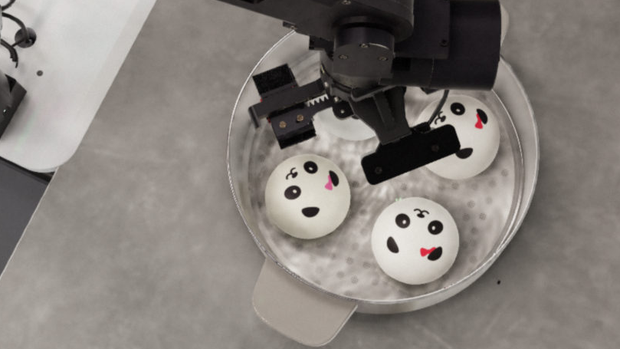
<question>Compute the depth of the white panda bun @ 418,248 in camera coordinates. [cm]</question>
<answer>approximately 79.7 cm</answer>
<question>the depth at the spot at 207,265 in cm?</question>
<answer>approximately 85.6 cm</answer>
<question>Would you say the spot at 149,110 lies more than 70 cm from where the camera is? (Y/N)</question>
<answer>Y</answer>
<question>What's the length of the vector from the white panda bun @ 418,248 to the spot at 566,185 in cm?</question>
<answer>approximately 15.1 cm</answer>
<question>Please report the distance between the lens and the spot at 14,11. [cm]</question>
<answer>approximately 91.5 cm</answer>
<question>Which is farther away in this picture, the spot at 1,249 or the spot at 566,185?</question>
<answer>the spot at 1,249</answer>
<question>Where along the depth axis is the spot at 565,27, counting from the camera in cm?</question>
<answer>approximately 89.0 cm</answer>
